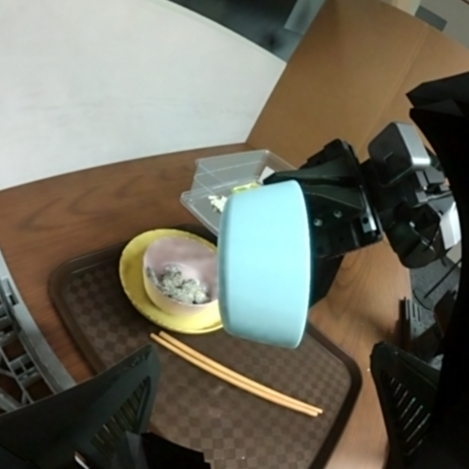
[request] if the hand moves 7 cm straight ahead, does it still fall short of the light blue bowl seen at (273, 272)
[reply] no
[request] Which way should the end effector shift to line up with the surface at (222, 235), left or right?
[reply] left
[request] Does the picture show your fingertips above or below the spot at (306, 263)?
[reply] below
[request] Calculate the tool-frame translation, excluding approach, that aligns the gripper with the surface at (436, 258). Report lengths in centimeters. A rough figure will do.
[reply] right by 23 cm; down by 6 cm
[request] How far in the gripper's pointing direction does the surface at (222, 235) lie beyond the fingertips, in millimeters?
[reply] about 63 mm
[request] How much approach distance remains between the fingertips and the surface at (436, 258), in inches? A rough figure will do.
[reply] about 7 in
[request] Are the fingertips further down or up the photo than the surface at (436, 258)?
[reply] down
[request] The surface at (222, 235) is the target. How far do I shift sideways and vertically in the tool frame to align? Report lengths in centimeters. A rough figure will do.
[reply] left by 2 cm; up by 3 cm
